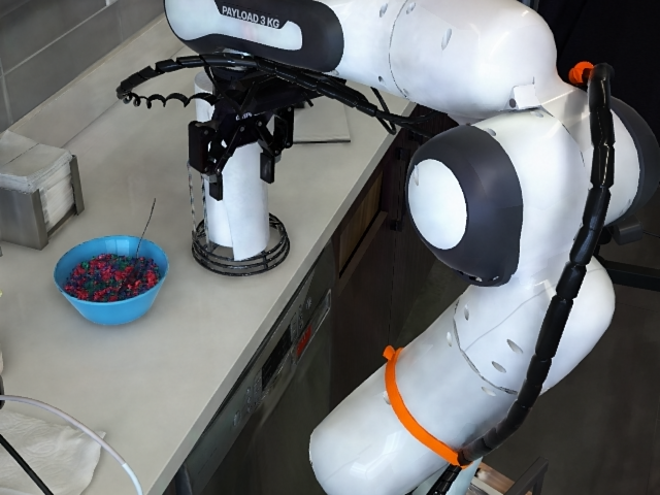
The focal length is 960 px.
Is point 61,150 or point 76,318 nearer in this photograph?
point 76,318

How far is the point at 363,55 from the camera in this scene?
2.683 feet

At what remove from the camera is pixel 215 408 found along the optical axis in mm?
1392

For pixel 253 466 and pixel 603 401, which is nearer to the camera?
pixel 253 466

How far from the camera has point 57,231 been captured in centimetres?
168.6

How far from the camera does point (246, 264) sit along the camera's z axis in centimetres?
162.5

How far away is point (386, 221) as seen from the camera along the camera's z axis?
86.74 inches

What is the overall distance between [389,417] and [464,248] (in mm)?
248

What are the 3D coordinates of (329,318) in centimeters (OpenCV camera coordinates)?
(-0.1, 13.8, 188.6)

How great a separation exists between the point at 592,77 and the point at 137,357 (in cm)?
92.8

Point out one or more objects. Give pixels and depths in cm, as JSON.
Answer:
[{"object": "paper towel holder", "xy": [273, 220], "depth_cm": 169.8}, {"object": "napkin holder", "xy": [32, 233], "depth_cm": 162.9}, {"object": "blue bowl", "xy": [136, 309], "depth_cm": 147.5}]

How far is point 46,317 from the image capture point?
1504 millimetres

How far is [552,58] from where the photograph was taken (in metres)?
0.749

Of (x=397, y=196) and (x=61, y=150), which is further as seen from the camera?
(x=397, y=196)

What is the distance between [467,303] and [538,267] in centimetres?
8.7

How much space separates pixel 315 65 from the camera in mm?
839

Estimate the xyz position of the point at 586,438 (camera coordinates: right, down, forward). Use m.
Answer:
(0.662, 0.494, 2.485)

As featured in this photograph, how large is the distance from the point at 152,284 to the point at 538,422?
1373 mm
